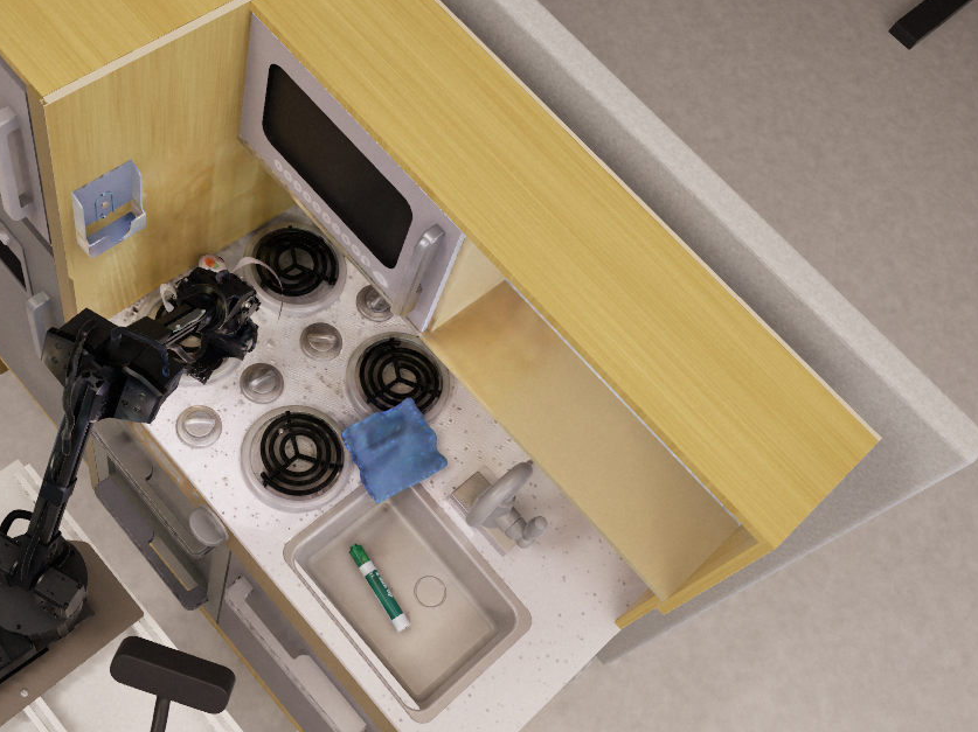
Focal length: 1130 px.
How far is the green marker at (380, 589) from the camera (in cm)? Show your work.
True size ≈ 9.2 cm
Opposite edges: (364, 563), (405, 629)
Apparent size = √((405 - 364)² + (629 - 563)²) = 78 px
Depth = focal length · true size / apparent size = 1130 · 9.2 / 78 = 133.3 cm
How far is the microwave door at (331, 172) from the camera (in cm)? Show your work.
True size ≈ 30.4 cm
Opposite edges: (245, 81), (442, 288)
Apparent size = √((442 - 245)² + (288 - 81)²) = 286 px
Depth = focal length · true size / apparent size = 1130 · 30.4 / 286 = 120.1 cm
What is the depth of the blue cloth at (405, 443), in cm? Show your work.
True size ≈ 10.4 cm
Opposite edges: (358, 467), (433, 430)
Apparent size = √((433 - 358)² + (467 - 430)²) = 84 px
Depth = focal length · true size / apparent size = 1130 · 10.4 / 84 = 139.9 cm
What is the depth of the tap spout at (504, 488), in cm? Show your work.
True size ≈ 9.3 cm
Opposite edges: (469, 525), (529, 464)
Apparent size = √((529 - 469)² + (525 - 464)²) = 86 px
Depth = focal length · true size / apparent size = 1130 · 9.3 / 86 = 122.2 cm
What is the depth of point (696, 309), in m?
1.022
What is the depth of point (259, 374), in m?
1.389
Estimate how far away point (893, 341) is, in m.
2.387
